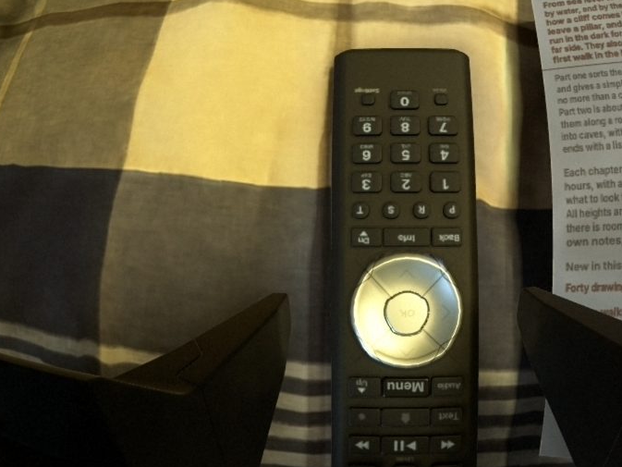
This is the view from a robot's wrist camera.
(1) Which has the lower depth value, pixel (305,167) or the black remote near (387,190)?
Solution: The black remote near (387,190).
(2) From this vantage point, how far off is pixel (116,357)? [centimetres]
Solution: About 13.1 cm.
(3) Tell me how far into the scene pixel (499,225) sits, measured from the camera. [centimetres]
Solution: About 14.2 cm.
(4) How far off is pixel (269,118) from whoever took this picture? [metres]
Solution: About 0.149 m.
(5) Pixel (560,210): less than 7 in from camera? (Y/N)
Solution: Y.
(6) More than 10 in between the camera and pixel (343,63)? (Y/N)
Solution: N.
